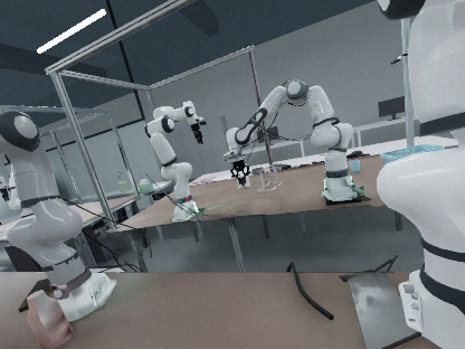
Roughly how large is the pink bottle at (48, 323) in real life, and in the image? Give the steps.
Physical size ≈ 18.7 cm
Opposite edges: (33, 293), (60, 346)
Size in pixels = √((60 − 33)² + (346 − 293)²) = 59 px
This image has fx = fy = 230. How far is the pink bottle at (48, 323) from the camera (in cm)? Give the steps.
Depth = focal length × physical size ÷ size in pixels = 230 × 18.7 ÷ 59 = 72.9 cm
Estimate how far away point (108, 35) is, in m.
1.336
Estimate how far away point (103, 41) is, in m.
1.360
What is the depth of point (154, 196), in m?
3.130
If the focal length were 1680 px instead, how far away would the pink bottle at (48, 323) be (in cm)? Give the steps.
Depth = focal length × physical size ÷ size in pixels = 1680 × 18.7 ÷ 59 = 532.5 cm
